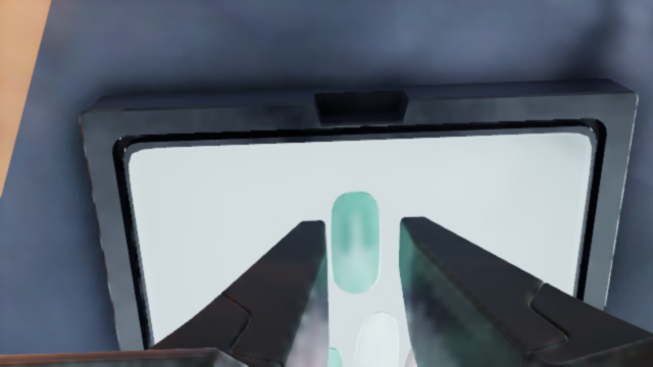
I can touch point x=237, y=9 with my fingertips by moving two centimetres left, four centimetres up and one centimetre forward.
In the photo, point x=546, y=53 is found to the right of the gripper.
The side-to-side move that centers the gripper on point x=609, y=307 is five centimetres right.
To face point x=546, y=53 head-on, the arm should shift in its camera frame up.
